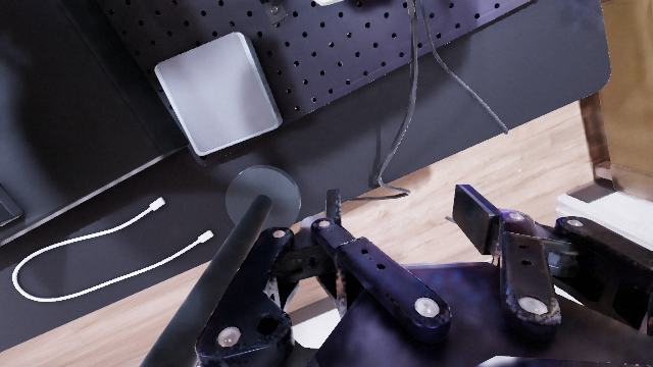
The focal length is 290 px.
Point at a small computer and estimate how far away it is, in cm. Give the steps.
Position in the image: (231, 103)
Opposite edges: (175, 112), (265, 76)
Size in the image = sqrt((265 - 175)^2 + (112 - 76)^2) = 97 px
Physical size ≈ 11.9 cm
Depth = focal length * physical size / size in the image = 290 * 11.9 / 97 = 35.6 cm
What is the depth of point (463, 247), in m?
1.298
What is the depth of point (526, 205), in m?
1.240
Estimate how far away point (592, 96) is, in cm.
111.0
